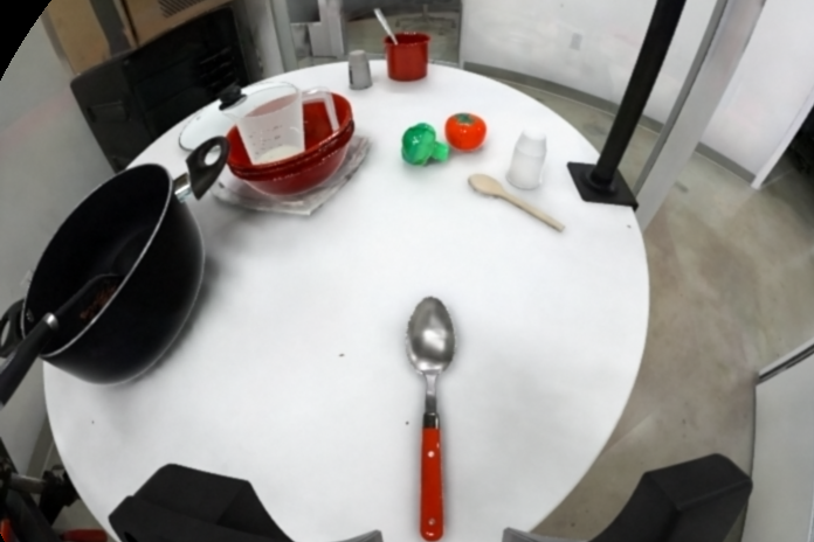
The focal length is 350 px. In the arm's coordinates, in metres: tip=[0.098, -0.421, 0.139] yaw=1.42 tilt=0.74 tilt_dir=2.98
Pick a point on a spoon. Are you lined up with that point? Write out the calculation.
Spoon: at (435, 352)
Where the gripper would land if lowered vertically: (439, 519)
Gap right in the image ≈ 0.000 m
Gap up in the image ≈ 0.135 m
Image right, in the arm's axes = (cos(yaw), sin(yaw)) = (cos(1.42), sin(1.42)) = (0.150, 0.989)
Image up, in the arm's axes = (-sin(yaw), cos(yaw)) = (-0.989, 0.150)
Move = gap right · image right + gap up · image up = 0.000 · (0.150, 0.989) + 0.135 · (-0.989, 0.150) = (-0.134, 0.020) m
Goal = tip + move = (0.098, -0.421) + (-0.134, 0.020) = (-0.036, -0.401) m
Length of the move = √((-0.134)² + 0.020²) = 0.135 m
Lined up (within 0.02 m)? 0.135 ≥ 0.02, so no
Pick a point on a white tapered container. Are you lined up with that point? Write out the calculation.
White tapered container: at (526, 171)
Where the gripper would land if lowered vertically: (439, 519)
Gap right in the image ≈ 0.105 m
Gap up in the image ≈ 0.348 m
Image right, in the arm's axes = (cos(yaw), sin(yaw)) = (cos(1.42), sin(1.42)) = (0.150, 0.989)
Image up, in the arm's axes = (-sin(yaw), cos(yaw)) = (-0.989, 0.150)
Move = gap right · image right + gap up · image up = 0.105 · (0.150, 0.989) + 0.348 · (-0.989, 0.150) = (-0.328, 0.156) m
Goal = tip + move = (0.098, -0.421) + (-0.328, 0.156) = (-0.230, -0.265) m
Length of the move = √((-0.328)² + 0.156²) = 0.363 m
Lined up (within 0.02 m)? 0.363 ≥ 0.02, so no
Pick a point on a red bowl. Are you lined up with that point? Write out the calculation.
Red bowl: at (282, 183)
Where the gripper would land if lowered vertically: (439, 519)
Gap right in the image ≈ -0.168 m
Gap up in the image ≈ 0.307 m
Image right, in the arm's axes = (cos(yaw), sin(yaw)) = (cos(1.42), sin(1.42)) = (0.150, 0.989)
Image up, in the arm's axes = (-sin(yaw), cos(yaw)) = (-0.989, 0.150)
Move = gap right · image right + gap up · image up = -0.168 · (0.150, 0.989) + 0.307 · (-0.989, 0.150) = (-0.329, -0.120) m
Goal = tip + move = (0.098, -0.421) + (-0.329, -0.120) = (-0.231, -0.541) m
Length of the move = √((-0.329)² + (-0.120)²) = 0.350 m
Lined up (within 0.02 m)? 0.350 ≥ 0.02, so no
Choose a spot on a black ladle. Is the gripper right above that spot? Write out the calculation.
Black ladle: at (121, 272)
Where the gripper would land if lowered vertically: (439, 519)
Gap right in the image ≈ -0.387 m
Gap up in the image ≈ 0.210 m
Image right, in the arm's axes = (cos(yaw), sin(yaw)) = (cos(1.42), sin(1.42)) = (0.150, 0.989)
Image up, in the arm's axes = (-sin(yaw), cos(yaw)) = (-0.989, 0.150)
Move = gap right · image right + gap up · image up = -0.387 · (0.150, 0.989) + 0.210 · (-0.989, 0.150) = (-0.266, -0.351) m
Goal = tip + move = (0.098, -0.421) + (-0.266, -0.351) = (-0.168, -0.772) m
Length of the move = √((-0.266)² + (-0.351)²) = 0.440 m
Lined up (within 0.02 m)? 0.440 ≥ 0.02, so no
